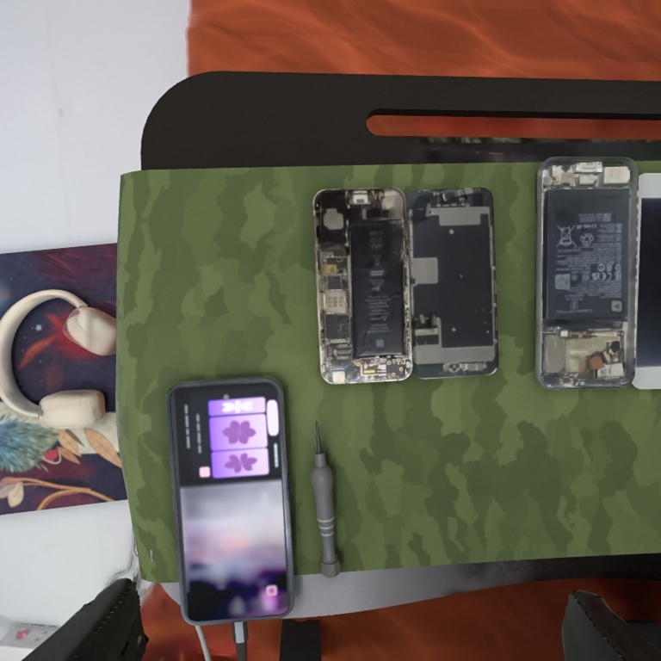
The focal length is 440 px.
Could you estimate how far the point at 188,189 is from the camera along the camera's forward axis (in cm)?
31.1

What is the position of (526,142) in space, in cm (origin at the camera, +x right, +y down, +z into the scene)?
(14.3, -13.8, 32.4)

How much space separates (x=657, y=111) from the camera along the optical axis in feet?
1.079

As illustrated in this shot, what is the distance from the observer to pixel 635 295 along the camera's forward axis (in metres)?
0.322

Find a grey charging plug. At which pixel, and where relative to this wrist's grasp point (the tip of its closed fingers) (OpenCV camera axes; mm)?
[237, 636], offset (-71, 164, 229)

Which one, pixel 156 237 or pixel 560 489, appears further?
pixel 560 489

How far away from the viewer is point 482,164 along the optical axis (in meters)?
0.321

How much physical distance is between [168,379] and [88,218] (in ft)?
1.357

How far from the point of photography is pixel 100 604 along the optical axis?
3.10 inches

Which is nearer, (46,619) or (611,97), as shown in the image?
(611,97)

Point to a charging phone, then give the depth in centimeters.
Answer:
[237, 568], 31.2 centimeters

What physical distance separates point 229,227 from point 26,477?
0.526 meters

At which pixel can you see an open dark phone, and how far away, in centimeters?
(575,231), 31.7 centimeters

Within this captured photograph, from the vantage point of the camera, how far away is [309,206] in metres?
0.316

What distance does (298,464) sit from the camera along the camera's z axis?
32.4 cm

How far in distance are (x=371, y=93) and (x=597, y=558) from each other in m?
0.388

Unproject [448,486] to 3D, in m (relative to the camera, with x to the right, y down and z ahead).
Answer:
(0.088, 0.117, 0.331)

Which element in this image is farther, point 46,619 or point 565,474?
point 46,619

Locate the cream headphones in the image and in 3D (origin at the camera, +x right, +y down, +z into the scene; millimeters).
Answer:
[90, 329], at (-295, -2, 545)

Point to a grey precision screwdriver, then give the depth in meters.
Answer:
[326,519], 0.312 meters

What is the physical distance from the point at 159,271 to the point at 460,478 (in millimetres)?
266

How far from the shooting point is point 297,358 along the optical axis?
32.0cm
